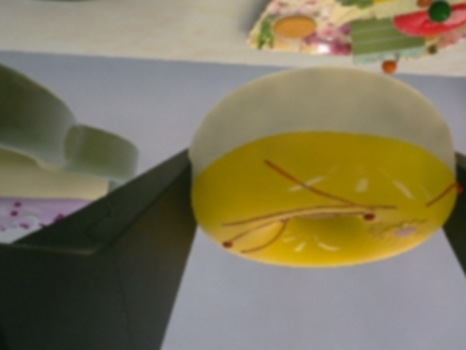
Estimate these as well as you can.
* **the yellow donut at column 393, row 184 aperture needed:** 57mm
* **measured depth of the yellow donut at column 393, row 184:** 77mm
